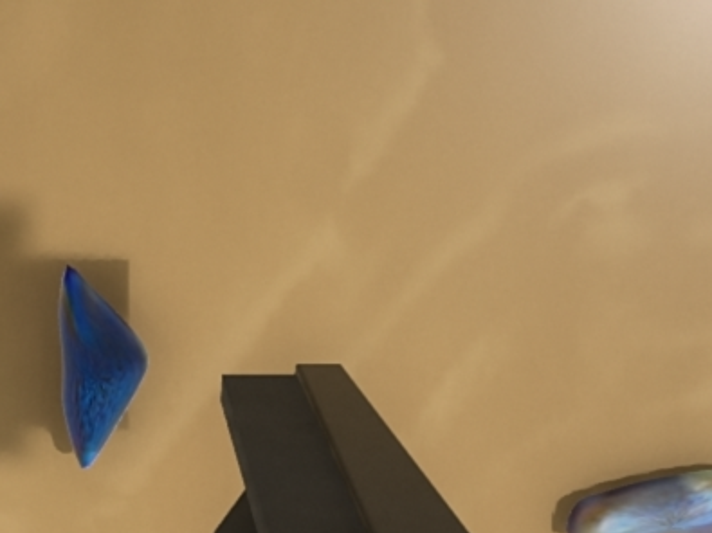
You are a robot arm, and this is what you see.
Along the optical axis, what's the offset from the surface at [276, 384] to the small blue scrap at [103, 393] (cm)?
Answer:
2.6
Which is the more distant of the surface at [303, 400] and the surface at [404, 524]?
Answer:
surface at [303, 400]
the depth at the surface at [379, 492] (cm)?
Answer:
10.4
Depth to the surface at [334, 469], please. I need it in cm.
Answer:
10.9
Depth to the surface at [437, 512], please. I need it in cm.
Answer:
10.2
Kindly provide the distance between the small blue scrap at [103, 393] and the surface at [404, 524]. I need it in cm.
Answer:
6.3
